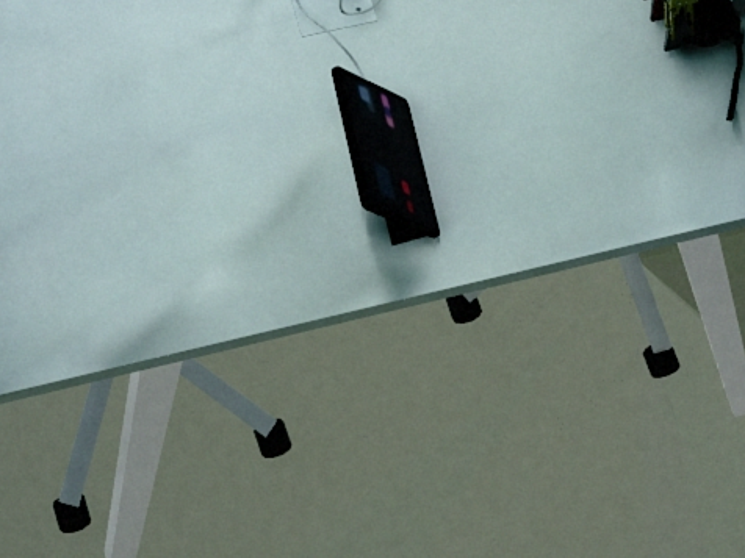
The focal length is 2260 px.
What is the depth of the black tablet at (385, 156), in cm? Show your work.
True size ≈ 23.4 cm
Edges: (366, 79), (406, 242)
Size in the image = √((406 - 366)² + (242 - 79)²) = 168 px
Depth = focal length × true size / size in the image = 2260 × 23.4 / 168 = 314.8 cm
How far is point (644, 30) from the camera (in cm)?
319.4
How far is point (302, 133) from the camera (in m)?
3.098
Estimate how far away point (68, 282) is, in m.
2.970
